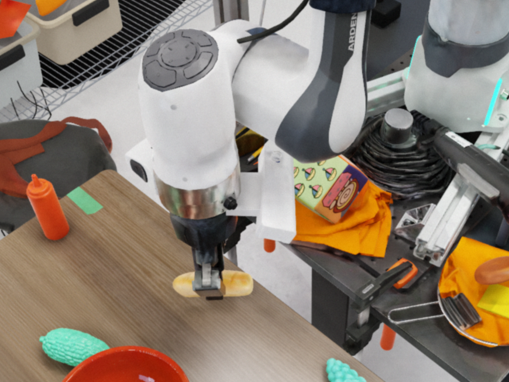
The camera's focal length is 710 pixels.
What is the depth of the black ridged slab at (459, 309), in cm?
92.7
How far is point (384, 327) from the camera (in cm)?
102.0
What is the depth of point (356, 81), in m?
0.645
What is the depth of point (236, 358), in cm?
87.7
